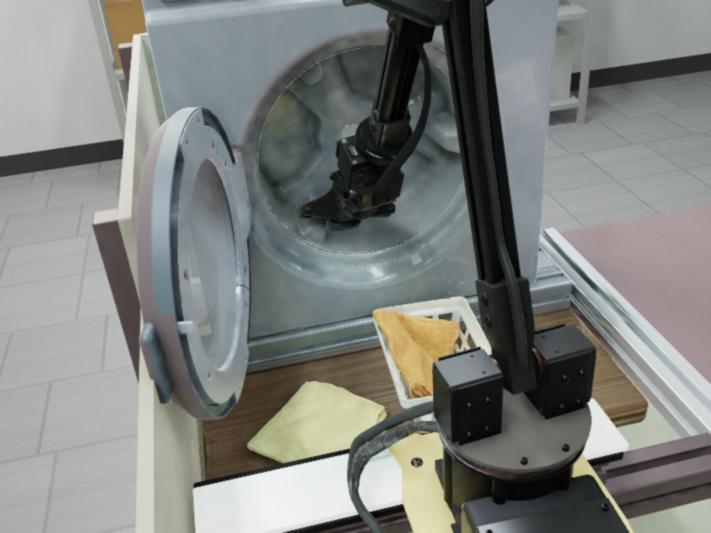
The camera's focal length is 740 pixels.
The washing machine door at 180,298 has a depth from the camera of 49.0 cm.
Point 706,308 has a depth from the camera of 107.0 cm.
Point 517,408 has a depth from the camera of 48.0 cm.
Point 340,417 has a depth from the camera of 73.5 cm.
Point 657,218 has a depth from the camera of 129.7 cm.
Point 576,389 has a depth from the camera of 46.3 cm.
